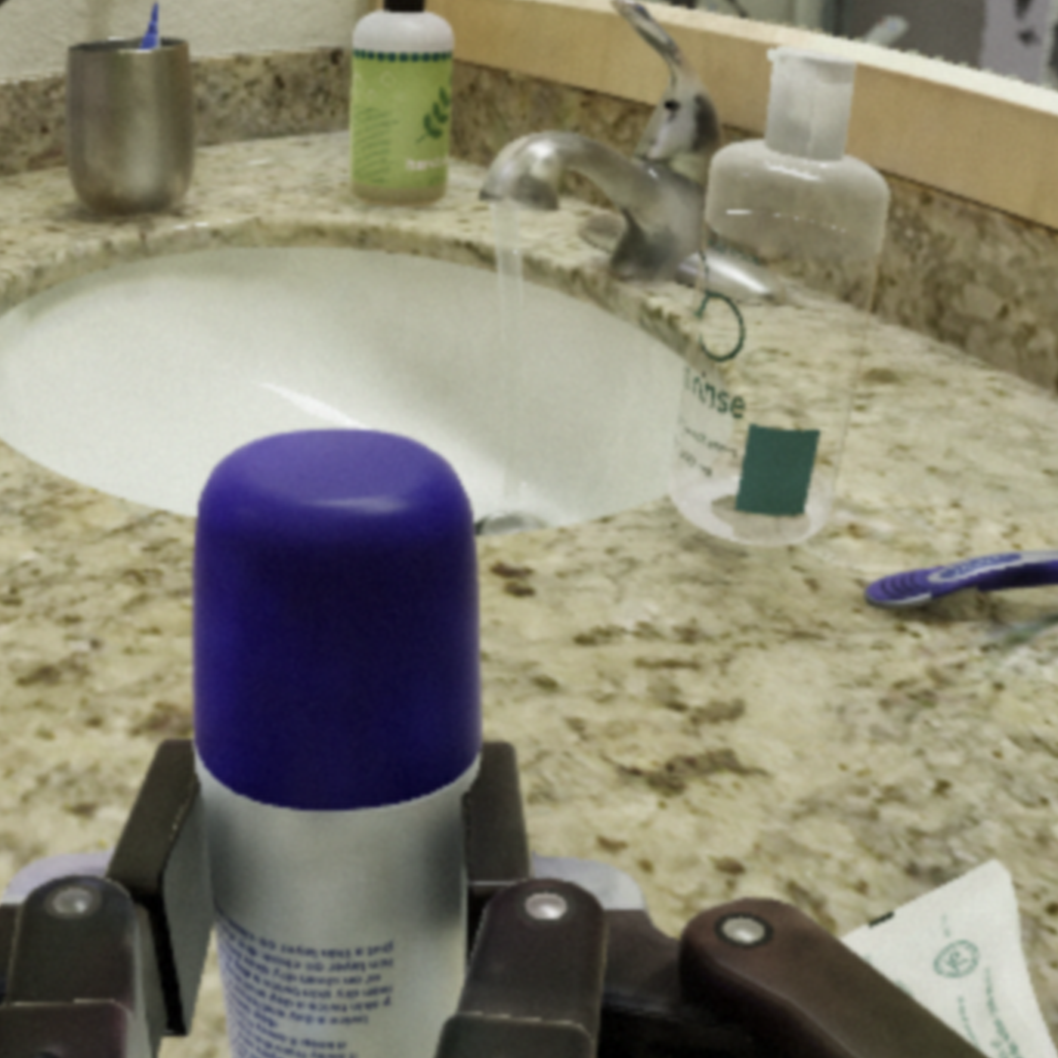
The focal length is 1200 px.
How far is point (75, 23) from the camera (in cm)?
84.1
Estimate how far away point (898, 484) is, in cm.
44.0
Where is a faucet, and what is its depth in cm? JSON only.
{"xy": [669, 202], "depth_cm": 63.3}
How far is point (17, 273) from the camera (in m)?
0.636
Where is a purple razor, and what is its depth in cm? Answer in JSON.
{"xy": [948, 580], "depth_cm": 35.8}
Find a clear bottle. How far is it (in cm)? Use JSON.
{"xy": [778, 471], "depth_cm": 37.4}
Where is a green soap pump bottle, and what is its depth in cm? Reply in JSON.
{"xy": [391, 143], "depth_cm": 73.8}
